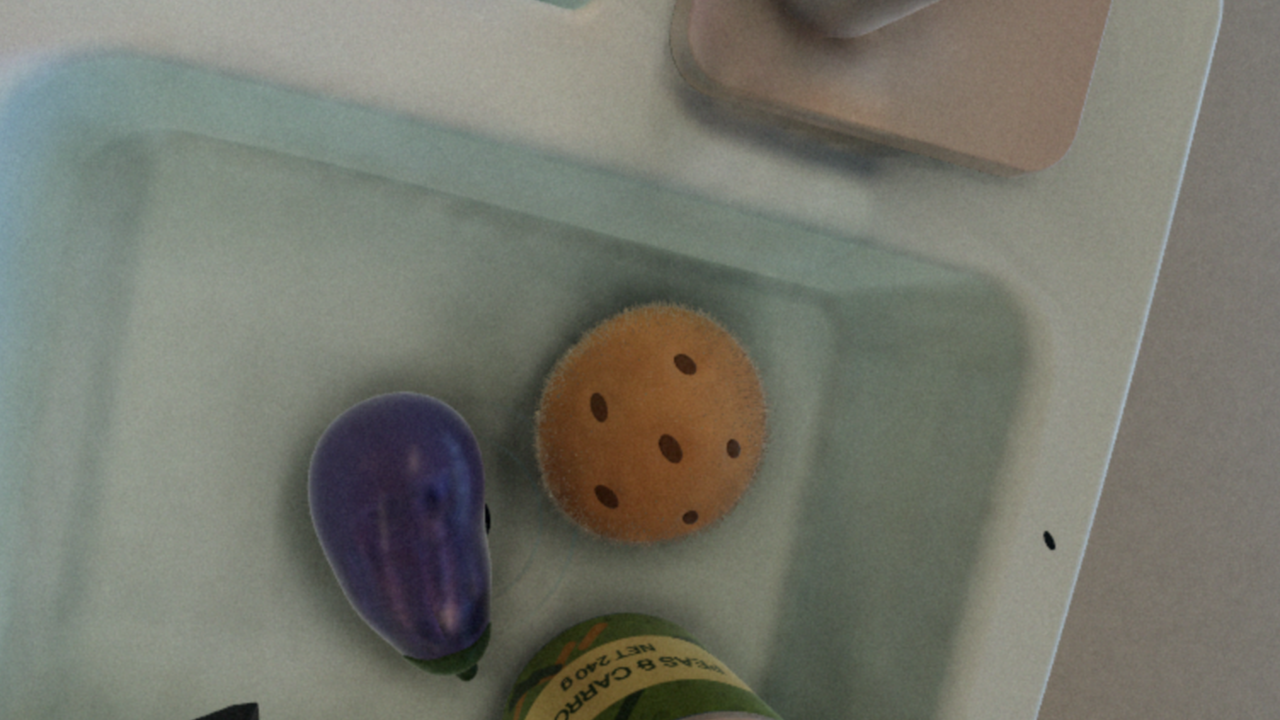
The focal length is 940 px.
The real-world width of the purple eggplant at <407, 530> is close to 0.036 m.
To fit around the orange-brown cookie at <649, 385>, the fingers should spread 0.057 m.
